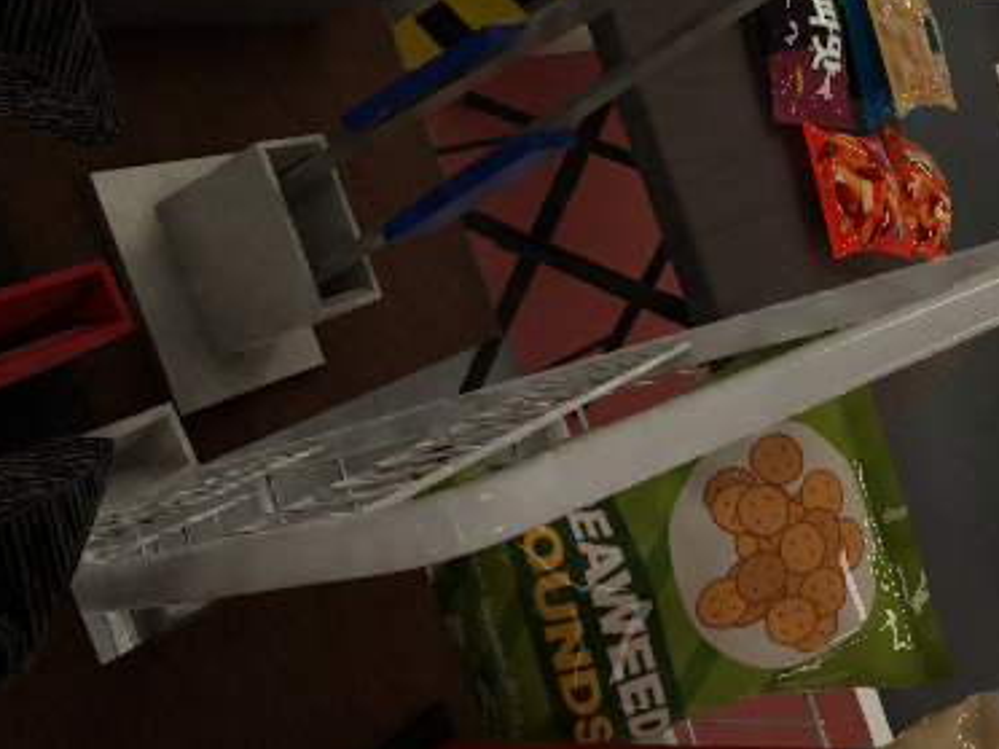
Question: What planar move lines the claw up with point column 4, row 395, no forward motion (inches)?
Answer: left 3.5 in and down 1.2 in

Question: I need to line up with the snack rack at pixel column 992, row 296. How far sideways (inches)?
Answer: right 8.5 in

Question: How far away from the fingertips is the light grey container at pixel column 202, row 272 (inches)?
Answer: approximately 6.7 in

